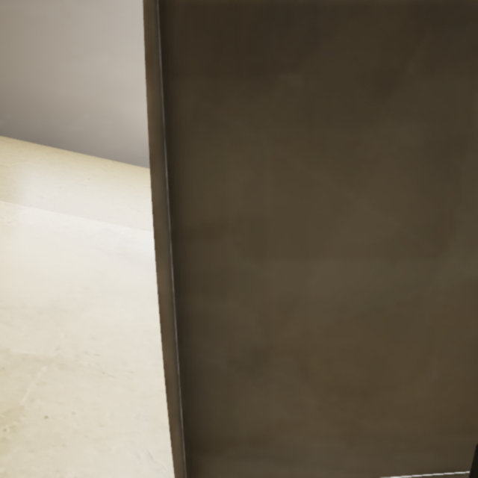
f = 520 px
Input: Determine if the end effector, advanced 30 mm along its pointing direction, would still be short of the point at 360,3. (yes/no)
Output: yes
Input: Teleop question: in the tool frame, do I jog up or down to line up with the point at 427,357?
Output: down
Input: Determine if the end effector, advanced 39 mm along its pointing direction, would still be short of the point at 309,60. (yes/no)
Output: yes
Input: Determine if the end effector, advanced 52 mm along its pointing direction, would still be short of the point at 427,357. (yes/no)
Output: yes
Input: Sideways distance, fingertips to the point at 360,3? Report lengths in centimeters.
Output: 3.8 cm right
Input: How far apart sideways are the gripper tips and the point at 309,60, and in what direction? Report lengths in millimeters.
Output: 24 mm right
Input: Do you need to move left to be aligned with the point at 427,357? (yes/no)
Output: no
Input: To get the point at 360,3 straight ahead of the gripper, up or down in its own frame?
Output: up
